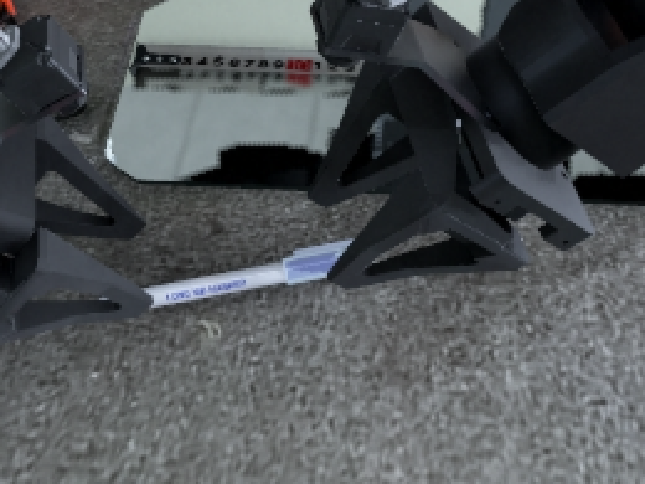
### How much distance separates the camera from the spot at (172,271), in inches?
18.9

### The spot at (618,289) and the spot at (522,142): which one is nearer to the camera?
spot at (522,142)

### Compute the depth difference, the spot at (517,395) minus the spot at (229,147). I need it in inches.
-3.3

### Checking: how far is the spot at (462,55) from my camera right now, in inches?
15.0

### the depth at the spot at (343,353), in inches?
17.8

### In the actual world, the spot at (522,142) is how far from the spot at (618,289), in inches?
5.2

